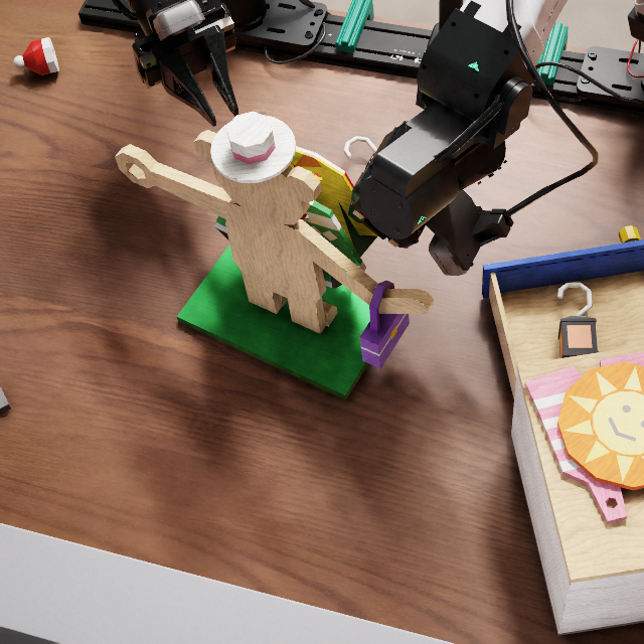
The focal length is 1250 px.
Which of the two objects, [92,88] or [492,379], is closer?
[492,379]

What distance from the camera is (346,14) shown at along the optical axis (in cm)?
146.9

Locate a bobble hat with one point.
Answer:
[47,61]

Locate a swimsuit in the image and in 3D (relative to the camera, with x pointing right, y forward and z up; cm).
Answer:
[550, 397], at (19.2, 105.3, -6.4)

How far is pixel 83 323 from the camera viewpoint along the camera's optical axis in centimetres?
130.6

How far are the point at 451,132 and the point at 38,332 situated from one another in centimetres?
53.1

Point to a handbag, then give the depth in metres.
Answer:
(375, 345), 1.164 metres

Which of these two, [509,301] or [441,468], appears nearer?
[441,468]

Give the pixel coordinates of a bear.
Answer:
(300, 337)

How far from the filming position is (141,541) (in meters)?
1.17

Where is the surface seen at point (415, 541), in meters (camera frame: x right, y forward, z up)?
(0.085, 1.146, -0.201)

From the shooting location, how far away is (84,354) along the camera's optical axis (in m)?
1.29

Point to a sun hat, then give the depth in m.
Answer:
(251, 148), 1.031 m

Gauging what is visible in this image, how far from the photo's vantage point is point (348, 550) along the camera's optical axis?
114.7 centimetres

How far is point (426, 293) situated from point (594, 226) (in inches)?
11.53

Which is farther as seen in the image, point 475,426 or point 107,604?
point 475,426

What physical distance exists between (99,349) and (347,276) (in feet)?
0.99

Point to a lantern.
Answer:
(579, 329)

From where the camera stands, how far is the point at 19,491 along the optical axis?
1.21 metres

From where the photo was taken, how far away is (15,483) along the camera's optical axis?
1214mm

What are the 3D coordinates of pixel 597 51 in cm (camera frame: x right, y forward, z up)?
(31.0, 141.0, 30.4)

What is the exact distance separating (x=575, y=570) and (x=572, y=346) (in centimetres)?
27.4

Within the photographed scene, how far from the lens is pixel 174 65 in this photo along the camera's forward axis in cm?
121.6
